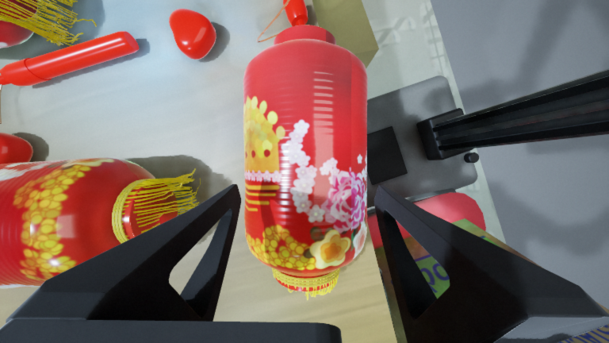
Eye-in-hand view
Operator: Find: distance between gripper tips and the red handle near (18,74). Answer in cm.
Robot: Roughly 34.0 centimetres.
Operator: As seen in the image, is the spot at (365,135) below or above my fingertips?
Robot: In the image, the spot at (365,135) is above the fingertips.
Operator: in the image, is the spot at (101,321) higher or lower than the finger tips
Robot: The spot at (101,321) is lower in the image.
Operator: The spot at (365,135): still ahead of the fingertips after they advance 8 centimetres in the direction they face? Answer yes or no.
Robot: no
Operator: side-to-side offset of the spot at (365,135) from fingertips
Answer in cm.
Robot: It comes to 4.5 centimetres to the right.
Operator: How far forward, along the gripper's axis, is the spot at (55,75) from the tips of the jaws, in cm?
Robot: I'd say 14.9 centimetres.
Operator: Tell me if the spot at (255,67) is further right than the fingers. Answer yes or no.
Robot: no
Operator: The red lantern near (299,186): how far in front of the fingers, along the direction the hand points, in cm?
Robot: 0.8 centimetres.
